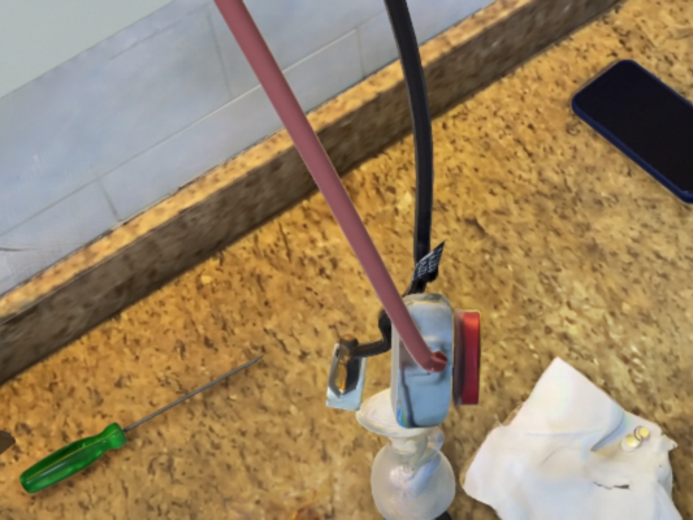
Prompt: distance camera the crumpled white paper at pixel <535, 479>
Give it in meters. Round it. Return JSON.
Response: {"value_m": 0.90}

Prompt: how far the crumpled white paper at pixel <535, 479> from the dark blue smartphone at pixel <639, 99>
Give it in meters. Round it. Return JSON.
Response: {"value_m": 0.36}

Prompt: does the dark blue smartphone at pixel <639, 99> sit further than 0.8 m away from the lens
Return JSON.
Response: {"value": true}

Prompt: Taking depth into account, what's the distance between the spot at <629, 234> and the green screwdriver at pixel <65, 462> (meters)? Round it. Return JSON.
Response: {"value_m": 0.49}

Prompt: Given 0.6 m, is the spot at <471, 120> nearer the camera than that? Return JSON.
Response: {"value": false}

Prompt: What depth would a depth sensor at the camera report for the spot at <629, 234> (meters)? Round it. Return JSON.
Response: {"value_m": 1.00}

Prompt: How much is the distance from the spot at <518, 385> to the spot at <333, 291> (meters)? Round it. Return JSON.
Response: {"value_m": 0.17}

Prompt: Work out how far the green screwdriver at pixel <65, 462> is from the camera's viewpoint. Give it in meters. Round it. Return JSON.
Response: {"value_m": 0.92}

